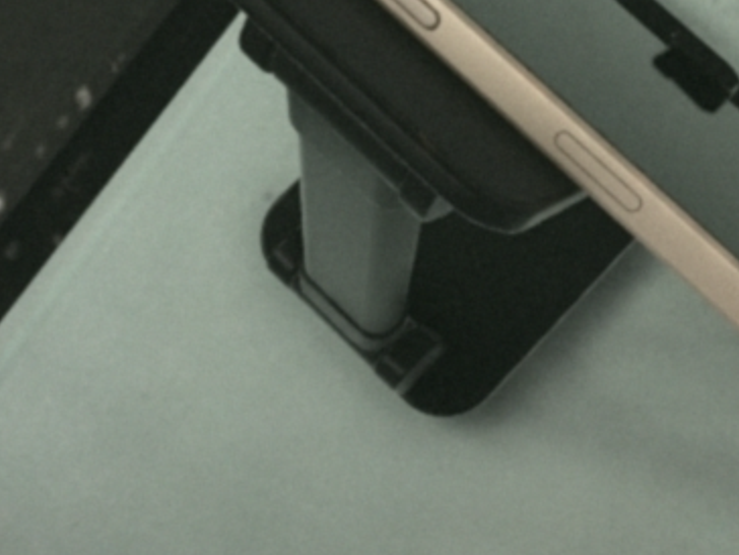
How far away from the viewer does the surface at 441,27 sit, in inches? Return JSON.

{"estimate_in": 5.5}

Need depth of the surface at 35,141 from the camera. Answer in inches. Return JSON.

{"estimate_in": 10.6}

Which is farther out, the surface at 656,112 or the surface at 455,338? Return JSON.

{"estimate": "surface at 455,338"}

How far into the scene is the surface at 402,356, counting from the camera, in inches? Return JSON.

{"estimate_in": 8.8}

